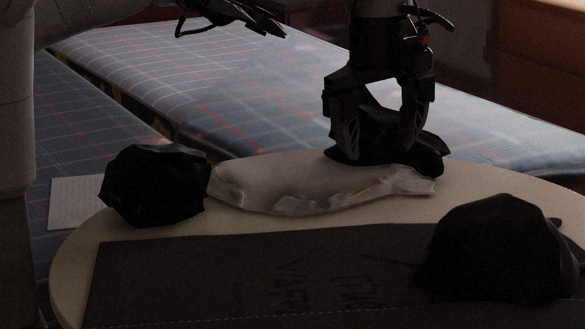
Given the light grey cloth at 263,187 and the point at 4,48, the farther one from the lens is the light grey cloth at 263,187.
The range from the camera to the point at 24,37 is 1.5 metres.
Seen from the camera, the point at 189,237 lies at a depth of 1.7 metres.
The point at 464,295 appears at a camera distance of 1.4 metres.
